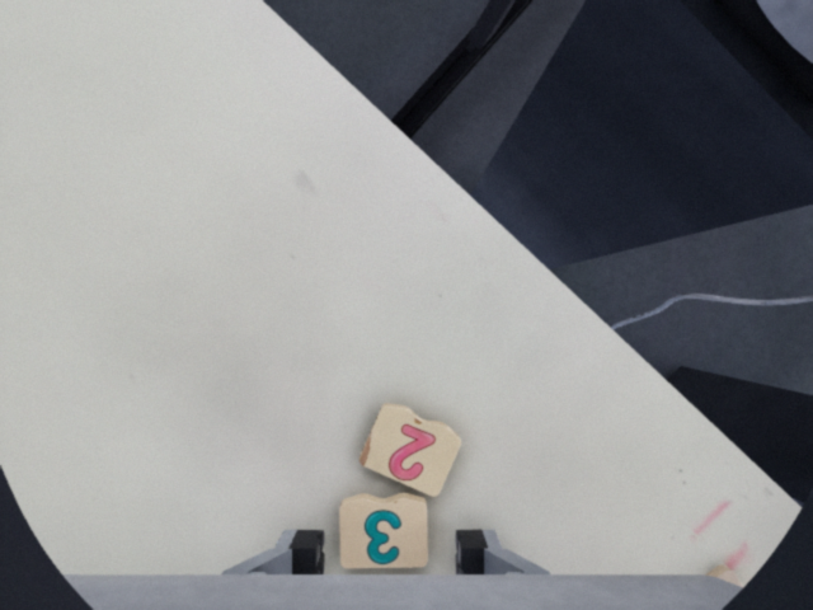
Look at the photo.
how far do I still have to push forward to be even with the number tile located at (x=377, y=540)
[centimeters] Reply in plain English. Answer: To be level with the number tile located at (x=377, y=540), the gripper must still advance 1.2 cm.
Vertical offset of the spot at pixel (x=84, y=231) w.r.t. gripper axis, tool frame. [centimeters] Reply in plain English. Answer: In the eye-in-hand camera, the up/down gap between the gripper's aim and the spot at pixel (x=84, y=231) is 12.2 cm up.
I'd like to know the vertical offset, gripper frame, from my fingers' line to the spot at pixel (x=595, y=113). [centimeters] Reply in plain English. Answer: The gripper's vertical error to the spot at pixel (x=595, y=113), expressed in its own frame, is 20.8 cm up.
Are my finger tips less than 30 cm off from the spot at pixel (x=743, y=525)? Write 1 for yes and 0 for no. Answer: 1
how far do the fingers have to go forward to get to the spot at pixel (x=595, y=113)
[centimeters] Reply in plain English. Answer: Along the gripper's pointing direction, the spot at pixel (x=595, y=113) lies ahead of the fingertips by 11.4 cm.
Which way is the spot at pixel (x=595, y=113) from the gripper, left or right? Reply in plain English. Answer: Aligning the TCP with the spot at pixel (x=595, y=113) requires a shift to the right.
Would you say the spot at pixel (x=84, y=231) is left or right of the gripper? Reply in plain English. Answer: The lateral correction needed for the spot at pixel (x=84, y=231) is to the left.
how far do the fingers have to go forward to get to the spot at pixel (x=84, y=231)
[centimeters] Reply in plain English. Answer: Projected onto the approach axis, the distance from the fingertips to the spot at pixel (x=84, y=231) comes to 1.9 cm.
